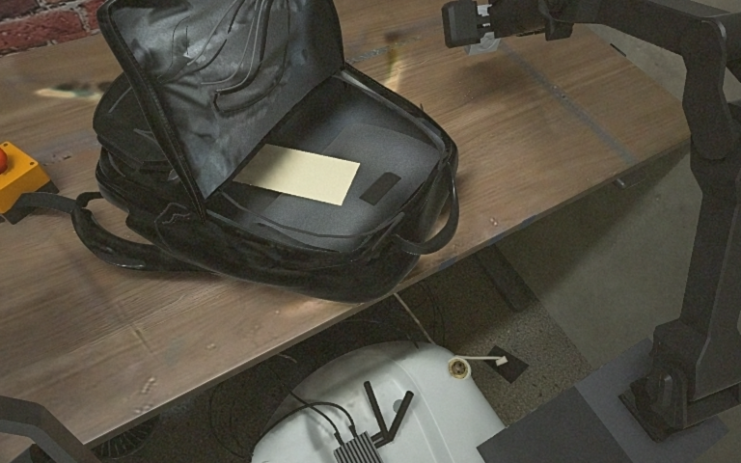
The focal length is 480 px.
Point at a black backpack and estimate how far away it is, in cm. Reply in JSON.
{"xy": [183, 55], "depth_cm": 50.1}
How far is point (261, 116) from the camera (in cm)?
60.8
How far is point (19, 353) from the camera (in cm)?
58.7
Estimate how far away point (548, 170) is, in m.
0.819
